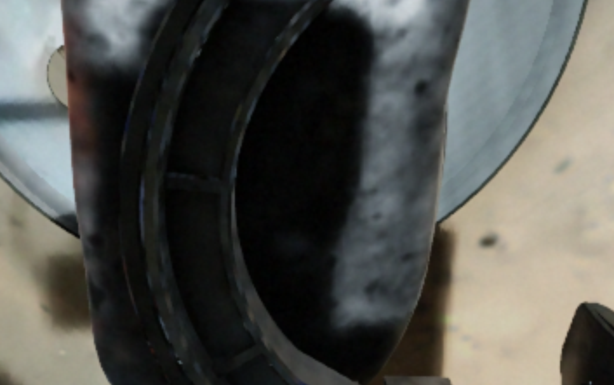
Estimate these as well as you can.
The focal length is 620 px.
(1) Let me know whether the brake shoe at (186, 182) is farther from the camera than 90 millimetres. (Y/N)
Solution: Y
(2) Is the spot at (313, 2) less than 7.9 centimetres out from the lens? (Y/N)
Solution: N
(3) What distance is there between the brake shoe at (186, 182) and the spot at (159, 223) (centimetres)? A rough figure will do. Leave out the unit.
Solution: 1
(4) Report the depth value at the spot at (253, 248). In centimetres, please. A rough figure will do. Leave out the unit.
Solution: 14
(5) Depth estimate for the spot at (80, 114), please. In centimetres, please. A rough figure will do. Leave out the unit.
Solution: 13
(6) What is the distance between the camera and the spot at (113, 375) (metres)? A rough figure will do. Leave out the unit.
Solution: 0.15
